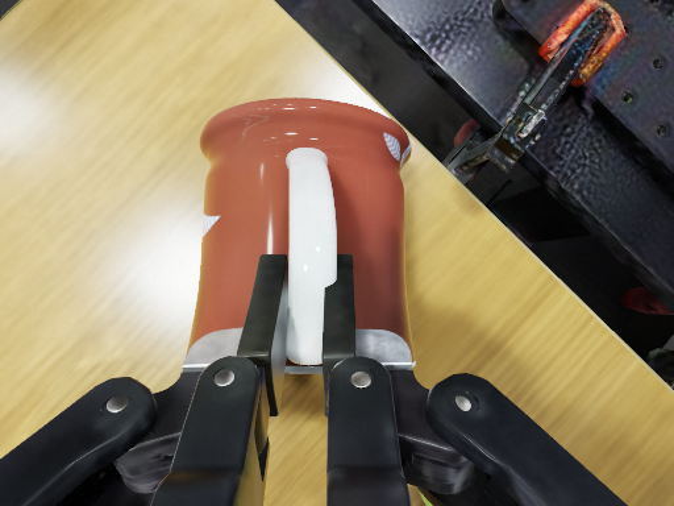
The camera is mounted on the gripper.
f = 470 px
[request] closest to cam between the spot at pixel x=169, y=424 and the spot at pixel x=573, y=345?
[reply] spot at pixel x=169, y=424
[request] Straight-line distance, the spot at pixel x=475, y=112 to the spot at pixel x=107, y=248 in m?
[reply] 0.215
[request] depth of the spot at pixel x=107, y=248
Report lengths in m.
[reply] 0.246
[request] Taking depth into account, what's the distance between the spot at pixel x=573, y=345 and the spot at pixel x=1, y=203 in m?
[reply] 0.317
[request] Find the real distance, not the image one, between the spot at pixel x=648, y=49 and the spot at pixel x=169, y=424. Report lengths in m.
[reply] 0.294
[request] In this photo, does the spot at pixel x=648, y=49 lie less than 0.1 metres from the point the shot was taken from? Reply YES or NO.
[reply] NO
